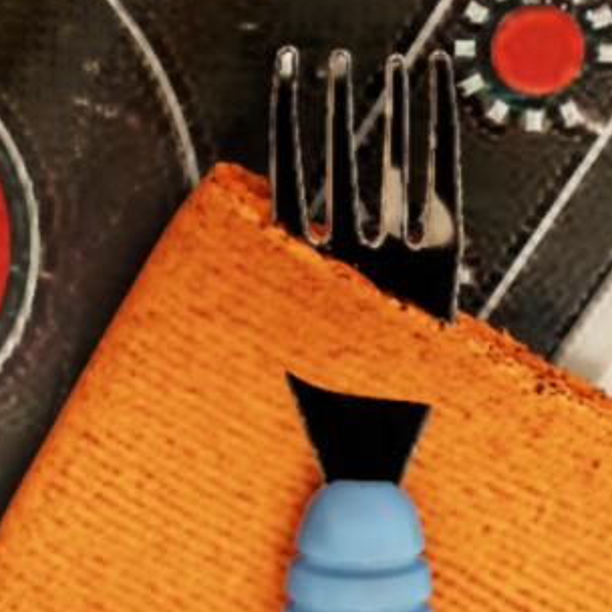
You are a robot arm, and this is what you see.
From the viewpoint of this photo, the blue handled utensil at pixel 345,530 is 14.8 cm away.
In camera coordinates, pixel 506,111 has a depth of 15.4 cm.
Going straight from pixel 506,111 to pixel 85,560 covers 8.4 cm.
